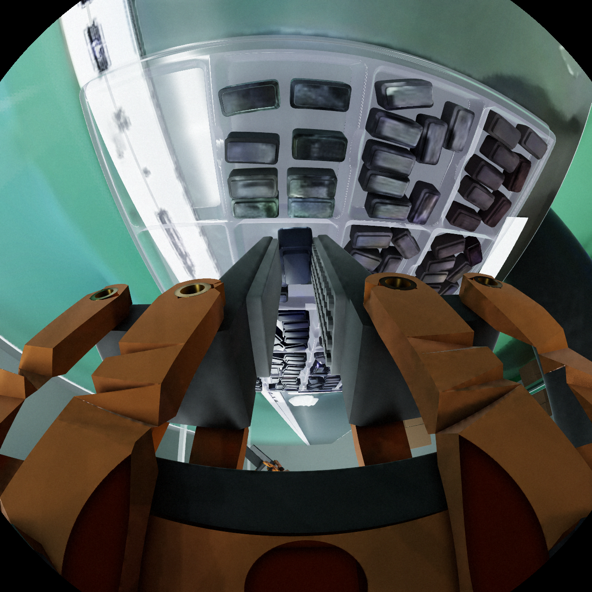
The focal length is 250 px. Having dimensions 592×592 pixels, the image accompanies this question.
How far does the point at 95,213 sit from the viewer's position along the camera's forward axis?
0.469 ft

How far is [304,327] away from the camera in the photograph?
9.76 inches

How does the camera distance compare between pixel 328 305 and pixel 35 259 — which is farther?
pixel 35 259

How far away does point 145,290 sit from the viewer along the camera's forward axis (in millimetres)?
222

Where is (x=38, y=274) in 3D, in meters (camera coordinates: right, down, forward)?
(-0.311, -0.025, 0.189)

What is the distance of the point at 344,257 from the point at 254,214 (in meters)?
0.087

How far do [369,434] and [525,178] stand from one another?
18.9 cm

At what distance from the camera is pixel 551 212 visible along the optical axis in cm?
22.2

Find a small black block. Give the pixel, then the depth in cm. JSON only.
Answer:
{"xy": [387, 162], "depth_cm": 11.3}

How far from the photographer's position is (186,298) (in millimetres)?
33

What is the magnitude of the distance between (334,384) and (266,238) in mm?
383

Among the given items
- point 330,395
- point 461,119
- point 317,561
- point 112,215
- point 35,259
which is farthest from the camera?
point 330,395

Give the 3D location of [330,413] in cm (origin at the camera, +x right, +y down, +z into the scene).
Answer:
(12.1, 40.7, 80.1)

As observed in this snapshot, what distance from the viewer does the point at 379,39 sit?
0.233ft

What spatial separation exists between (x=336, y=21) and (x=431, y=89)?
5.5cm

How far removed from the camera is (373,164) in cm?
11.4

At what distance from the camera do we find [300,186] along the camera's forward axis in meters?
0.125

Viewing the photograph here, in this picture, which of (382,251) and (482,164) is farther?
(382,251)
